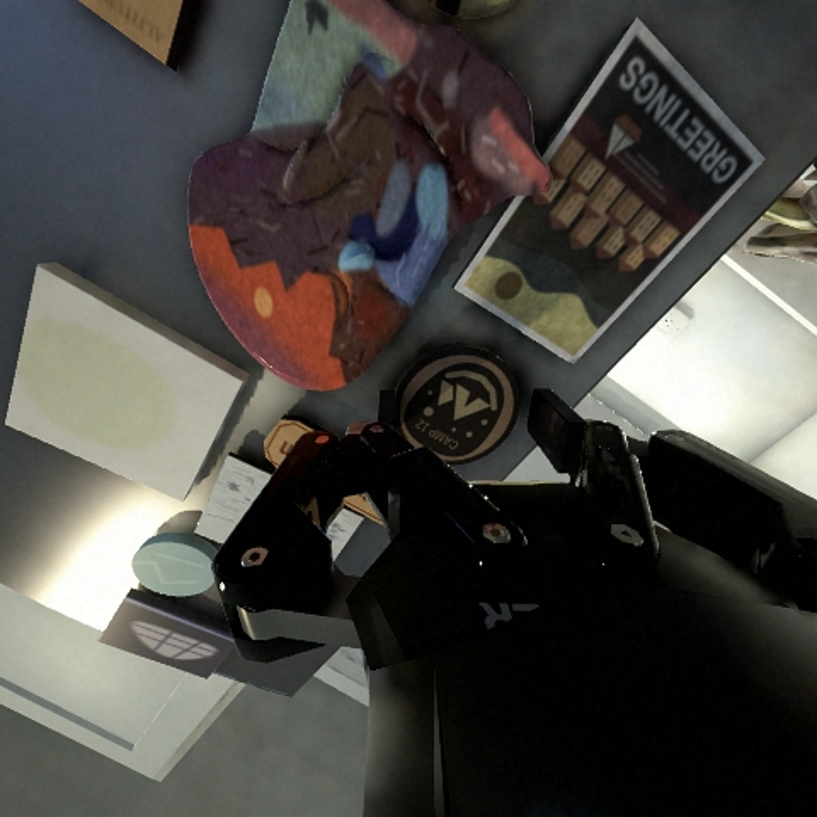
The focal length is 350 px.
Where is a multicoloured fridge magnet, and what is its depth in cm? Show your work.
Position in the image: (327, 159)
Edges: (211, 300), (473, 42)
Span in the image = √((473 − 211)² + (300 − 42)²) = 368 px
True span ≈ 12.4 cm
Distance from the camera = focal length × true span ÷ span in the image = 350 × 12.4 ÷ 368 = 11.8 cm
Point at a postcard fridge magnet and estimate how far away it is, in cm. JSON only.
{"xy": [661, 181], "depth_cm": 12.4}
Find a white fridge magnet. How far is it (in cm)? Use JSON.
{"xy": [138, 419], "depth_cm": 17.1}
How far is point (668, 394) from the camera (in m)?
0.863
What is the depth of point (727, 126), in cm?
11.7
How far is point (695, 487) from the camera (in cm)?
10.9
